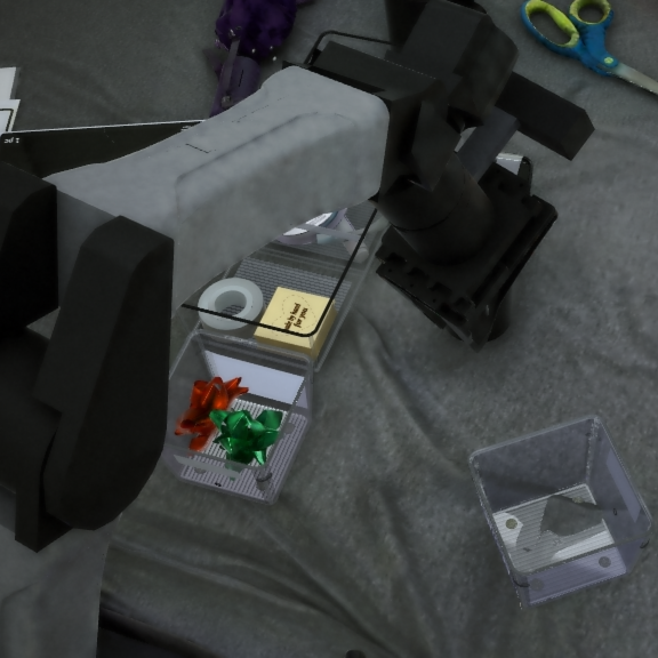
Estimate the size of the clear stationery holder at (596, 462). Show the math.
True size: about 11.4 cm
Edges: (537, 430), (594, 587)
Size in the image = sqrt((594 - 537)^2 + (587 - 430)^2) = 167 px
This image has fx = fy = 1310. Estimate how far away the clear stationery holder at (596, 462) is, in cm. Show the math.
Depth = focal length * true size / size in the image = 1310 * 11.4 / 167 = 89.4 cm
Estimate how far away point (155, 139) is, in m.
1.19
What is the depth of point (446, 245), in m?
0.80
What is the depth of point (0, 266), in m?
0.52
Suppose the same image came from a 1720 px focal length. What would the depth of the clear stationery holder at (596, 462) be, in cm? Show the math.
Depth = focal length * true size / size in the image = 1720 * 11.4 / 167 = 117.4 cm
